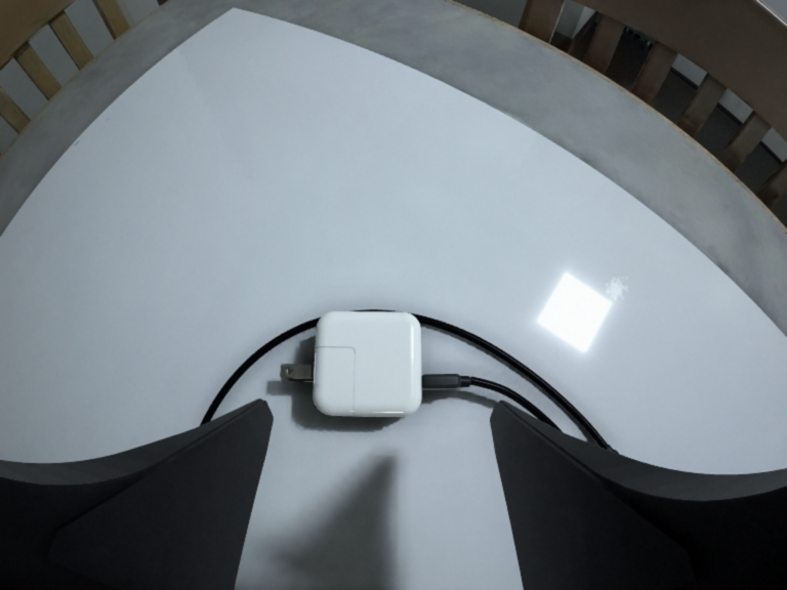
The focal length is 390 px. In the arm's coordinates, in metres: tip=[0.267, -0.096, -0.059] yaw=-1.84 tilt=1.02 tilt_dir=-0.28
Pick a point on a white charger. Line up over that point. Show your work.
White charger: pixel (387, 361)
Going straight down, the gripper lands at: (382, 413)
Offset right in the image ≈ 0.002 m
Offset up in the image ≈ 0.021 m
Image right, in the arm's axes = (cos(yaw), sin(yaw)) = (cos(-1.84), sin(-1.84)) = (-0.266, -0.964)
Image up, in the arm's axes = (-sin(yaw), cos(yaw)) = (0.964, -0.266)
Move = offset right × image right + offset up × image up = 0.002 × (-0.266, -0.964) + 0.021 × (0.964, -0.266) = (0.020, -0.008) m
Target = tip + move = (0.267, -0.096) + (0.020, -0.008) = (0.287, -0.104) m
Distance to move = √(0.020² + (-0.008)²) = 0.022 m
Lined up before moving (within 0.02 m)? 0.022 ≥ 0.02, so no
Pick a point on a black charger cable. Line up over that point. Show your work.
Black charger cable: pixel (499, 353)
Going straight down, the gripper lands at: (382, 413)
Offset right in the image ≈ 0.057 m
Offset up in the image ≈ 0.028 m
Image right, in the arm's axes = (cos(yaw), sin(yaw)) = (cos(-1.84), sin(-1.84)) = (-0.266, -0.964)
Image up, in the arm's axes = (-sin(yaw), cos(yaw)) = (0.964, -0.266)
Move = offset right × image right + offset up × image up = 0.057 × (-0.266, -0.964) + 0.028 × (0.964, -0.266) = (0.012, -0.062) m
Target = tip + move = (0.267, -0.096) + (0.012, -0.062) = (0.279, -0.158) m
Distance to move = √(0.012² + (-0.062)²) = 0.063 m
Lined up before moving (within 0.02 m)? 0.063 ≥ 0.02, so no
